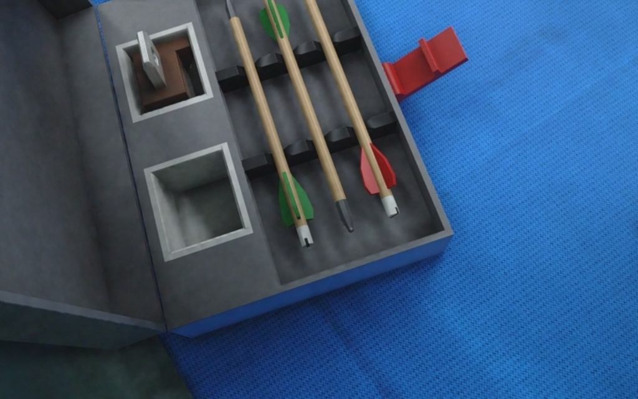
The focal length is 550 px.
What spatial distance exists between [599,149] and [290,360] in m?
0.247

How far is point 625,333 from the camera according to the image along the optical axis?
327mm

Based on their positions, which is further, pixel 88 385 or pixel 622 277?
pixel 622 277

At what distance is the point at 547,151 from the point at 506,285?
0.322ft

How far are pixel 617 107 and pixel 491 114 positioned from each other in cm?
8.5

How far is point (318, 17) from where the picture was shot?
37.1 centimetres

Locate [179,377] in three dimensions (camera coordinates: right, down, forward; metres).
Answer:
(-0.084, 0.107, 0.329)

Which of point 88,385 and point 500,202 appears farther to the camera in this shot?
point 500,202

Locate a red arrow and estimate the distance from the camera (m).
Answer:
(379,182), 0.328 m

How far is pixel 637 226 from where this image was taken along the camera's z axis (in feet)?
1.142

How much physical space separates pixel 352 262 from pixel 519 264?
0.375 ft

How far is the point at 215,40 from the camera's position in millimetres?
391

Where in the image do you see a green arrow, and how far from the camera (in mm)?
[294,206], 319 mm

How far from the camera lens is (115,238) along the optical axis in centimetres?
32.2

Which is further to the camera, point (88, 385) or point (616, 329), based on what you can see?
point (616, 329)

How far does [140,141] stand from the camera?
1.133ft

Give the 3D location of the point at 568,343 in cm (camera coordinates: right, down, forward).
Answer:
(15.0, 8.7, 32.8)

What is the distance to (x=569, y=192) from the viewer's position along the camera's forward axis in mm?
359

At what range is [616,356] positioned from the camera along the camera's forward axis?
324mm
